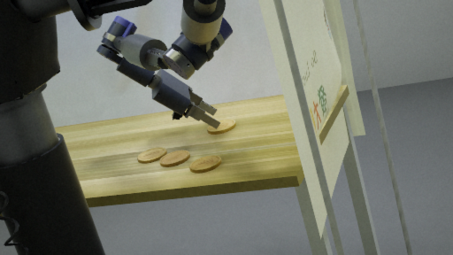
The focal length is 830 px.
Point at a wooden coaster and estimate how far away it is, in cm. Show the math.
Pixel: (231, 125)
Endpoints: (207, 131), (235, 122)
Size in pixels = sqrt((235 - 207)^2 + (131 - 122)^2) = 29 px
Real size: about 7.7 cm
Distance = focal length * real size / size in pixels = 830 * 7.7 / 29 = 220.4 cm
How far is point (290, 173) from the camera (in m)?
1.75
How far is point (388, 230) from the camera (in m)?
2.90
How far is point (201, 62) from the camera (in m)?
1.73
